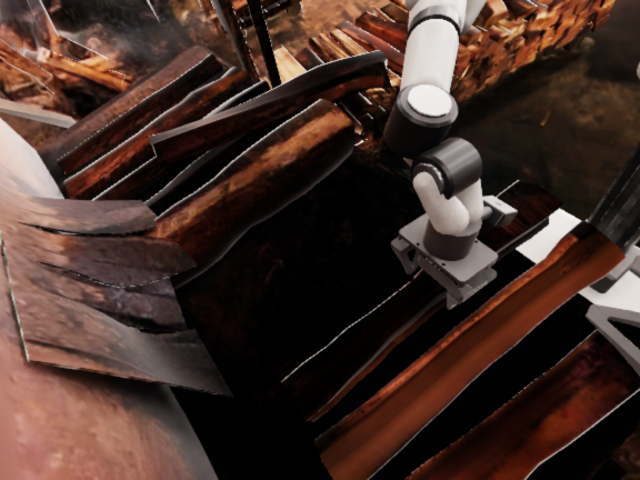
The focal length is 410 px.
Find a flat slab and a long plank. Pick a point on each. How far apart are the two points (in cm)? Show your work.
Flat slab: pixel (380, 337), depth ≈ 54.6 cm
Long plank: pixel (480, 335), depth ≈ 53.9 cm
Gap in the image plane ≈ 12.9 cm
Depth gap = 54.6 - 53.9 = 0.7 cm
Distance = sqrt(gap in the image plane^2 + depth gap^2) = sqrt(12.9^2 + 0.7^2) = 12.9 cm
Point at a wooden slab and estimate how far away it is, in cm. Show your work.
Location: (228, 123)
Opposite edges: (152, 146), (386, 65)
Apparent size = sqrt((386 - 152)^2 + (146 - 65)^2) = 248 px
Physical size ≈ 49.0 cm
Depth = focal length * physical size / apparent size = 410 * 49.0 / 248 = 81.0 cm
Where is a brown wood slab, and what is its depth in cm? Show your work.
Location: (123, 123)
Opposite edges: (61, 168), (218, 61)
Apparent size = sqrt((218 - 61)^2 + (168 - 61)^2) = 190 px
Physical size ≈ 46.0 cm
Depth = focal length * physical size / apparent size = 410 * 46.0 / 190 = 99.3 cm
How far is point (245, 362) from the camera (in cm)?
61.9
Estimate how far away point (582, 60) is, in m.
1.838
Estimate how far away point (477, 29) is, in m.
1.442
